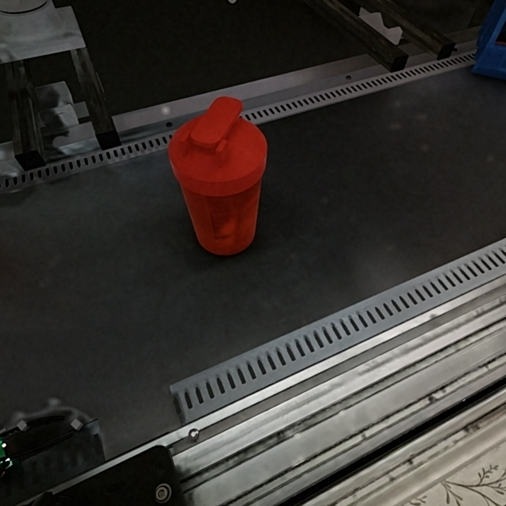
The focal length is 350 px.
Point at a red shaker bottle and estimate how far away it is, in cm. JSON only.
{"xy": [213, 184], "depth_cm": 30.7}
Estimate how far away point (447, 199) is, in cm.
48.1
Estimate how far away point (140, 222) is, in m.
0.454
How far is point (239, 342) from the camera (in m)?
0.368
